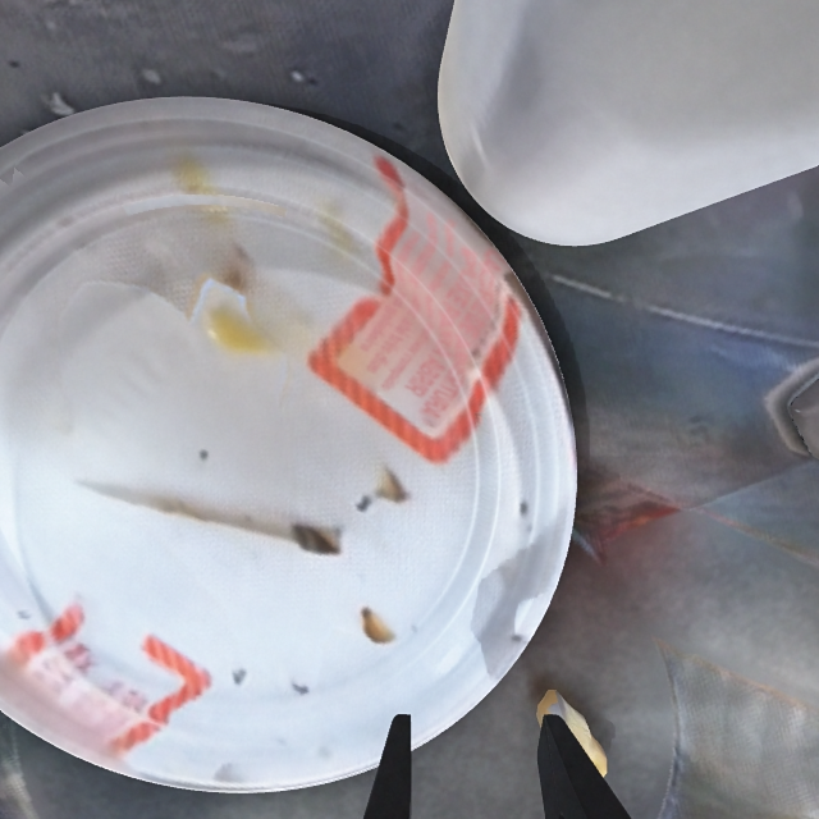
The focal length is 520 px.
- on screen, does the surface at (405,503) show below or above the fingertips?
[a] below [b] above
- [b]
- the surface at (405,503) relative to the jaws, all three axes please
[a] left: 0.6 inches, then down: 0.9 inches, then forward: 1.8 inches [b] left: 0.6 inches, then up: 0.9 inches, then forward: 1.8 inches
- [b]
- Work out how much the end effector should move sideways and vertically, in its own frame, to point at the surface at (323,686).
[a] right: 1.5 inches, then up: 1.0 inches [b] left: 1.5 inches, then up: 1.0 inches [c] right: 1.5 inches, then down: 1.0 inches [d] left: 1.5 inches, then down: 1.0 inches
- [d]
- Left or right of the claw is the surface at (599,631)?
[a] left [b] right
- [b]
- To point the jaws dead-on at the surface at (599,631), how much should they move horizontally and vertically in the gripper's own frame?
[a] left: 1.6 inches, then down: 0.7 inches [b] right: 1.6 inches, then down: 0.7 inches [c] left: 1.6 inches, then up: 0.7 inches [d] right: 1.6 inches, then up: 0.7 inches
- [b]
